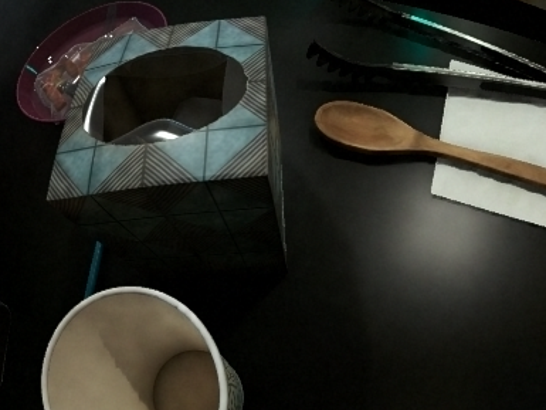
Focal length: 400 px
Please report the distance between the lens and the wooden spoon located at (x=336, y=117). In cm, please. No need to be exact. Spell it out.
Thirty-three centimetres.
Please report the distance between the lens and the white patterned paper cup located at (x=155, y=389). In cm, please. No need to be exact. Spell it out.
Twenty-four centimetres.
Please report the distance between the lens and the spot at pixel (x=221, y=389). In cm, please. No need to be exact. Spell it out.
Fifteen centimetres.
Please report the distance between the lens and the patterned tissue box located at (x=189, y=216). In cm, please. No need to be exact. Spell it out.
Twenty centimetres.
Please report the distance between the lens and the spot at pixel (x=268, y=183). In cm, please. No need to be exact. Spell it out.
Seventeen centimetres.
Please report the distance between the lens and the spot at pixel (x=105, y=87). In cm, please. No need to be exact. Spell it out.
Twenty-four centimetres.
